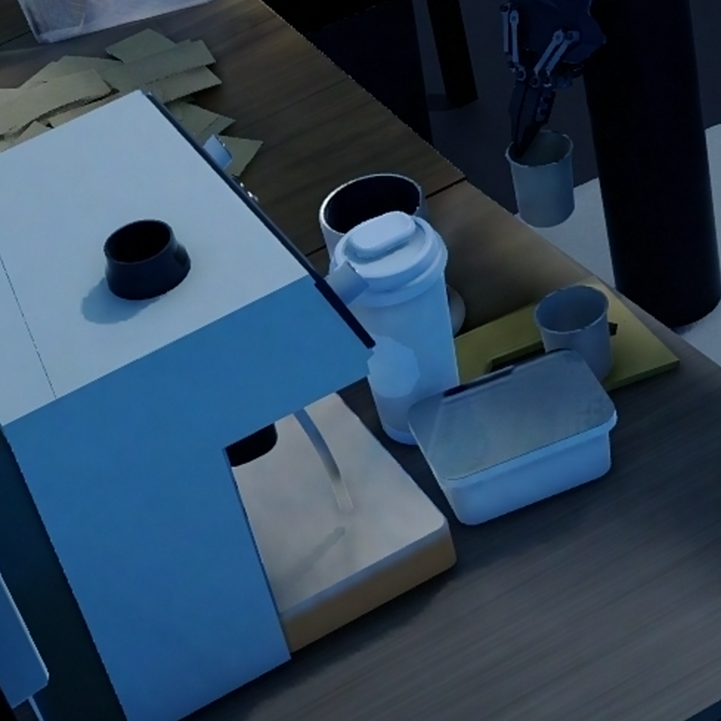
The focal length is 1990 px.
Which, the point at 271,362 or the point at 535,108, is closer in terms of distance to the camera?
the point at 271,362

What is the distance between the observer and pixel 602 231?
8.492 feet

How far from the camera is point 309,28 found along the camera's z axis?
295.3cm

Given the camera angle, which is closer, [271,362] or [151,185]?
[271,362]

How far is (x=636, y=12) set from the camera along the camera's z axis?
7.004 feet

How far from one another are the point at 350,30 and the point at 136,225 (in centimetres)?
142.4

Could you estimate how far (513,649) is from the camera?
1427 mm

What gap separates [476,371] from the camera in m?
1.653

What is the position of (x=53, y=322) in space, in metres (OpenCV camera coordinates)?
(-0.199, -0.024, 1.297)

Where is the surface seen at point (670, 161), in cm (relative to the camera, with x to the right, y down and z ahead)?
(35.2, -22.6, 226.2)

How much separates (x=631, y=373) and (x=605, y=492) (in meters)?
0.130

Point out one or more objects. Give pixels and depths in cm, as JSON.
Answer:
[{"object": "open cylindrical container", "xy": [541, 206], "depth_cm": 162.3}]

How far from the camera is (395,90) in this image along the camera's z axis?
2.782 metres

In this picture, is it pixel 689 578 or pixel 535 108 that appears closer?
pixel 689 578

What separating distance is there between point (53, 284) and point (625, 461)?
483mm

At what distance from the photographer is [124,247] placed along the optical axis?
132.4cm

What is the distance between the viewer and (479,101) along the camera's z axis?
3.352 metres

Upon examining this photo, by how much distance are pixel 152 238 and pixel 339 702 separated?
36.1 cm
